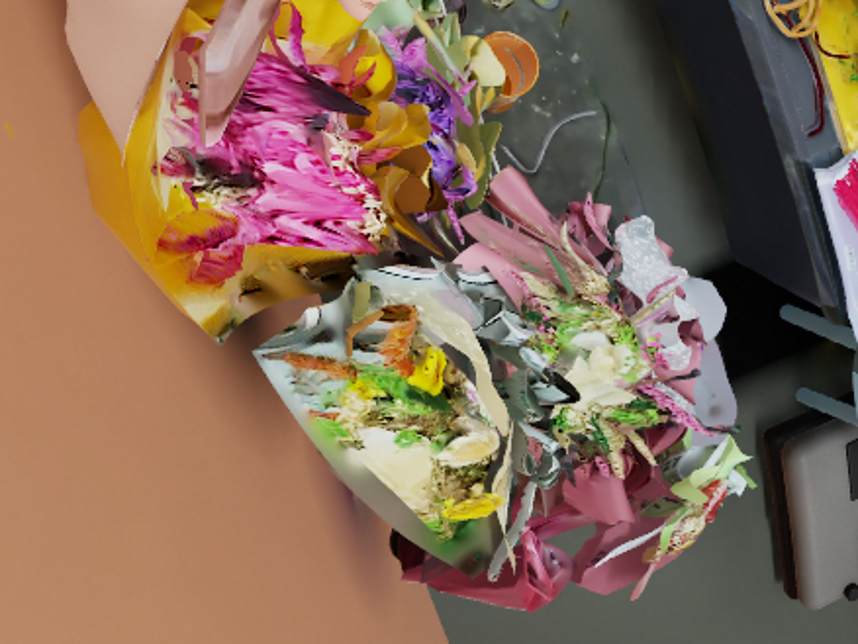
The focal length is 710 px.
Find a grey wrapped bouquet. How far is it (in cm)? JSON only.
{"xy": [447, 482], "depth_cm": 69.3}
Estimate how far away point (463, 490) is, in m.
0.706
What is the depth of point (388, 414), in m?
0.651
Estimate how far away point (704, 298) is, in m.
1.204
